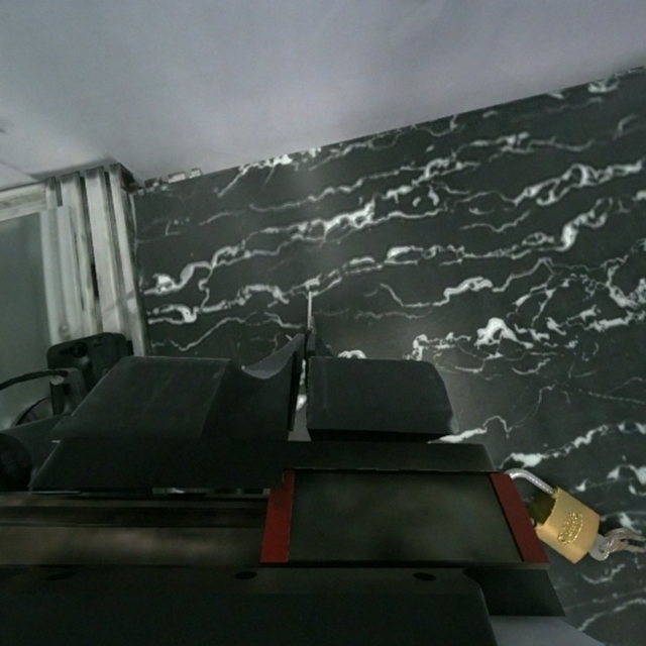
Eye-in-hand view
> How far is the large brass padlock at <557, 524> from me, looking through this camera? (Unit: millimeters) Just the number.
171
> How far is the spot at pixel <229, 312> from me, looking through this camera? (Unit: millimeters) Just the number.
213
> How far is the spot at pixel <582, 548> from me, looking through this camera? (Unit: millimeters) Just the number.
169
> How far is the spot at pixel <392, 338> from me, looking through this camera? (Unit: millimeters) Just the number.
207
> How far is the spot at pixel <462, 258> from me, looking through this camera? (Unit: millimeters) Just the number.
216
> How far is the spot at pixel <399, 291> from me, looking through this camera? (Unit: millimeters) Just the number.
213
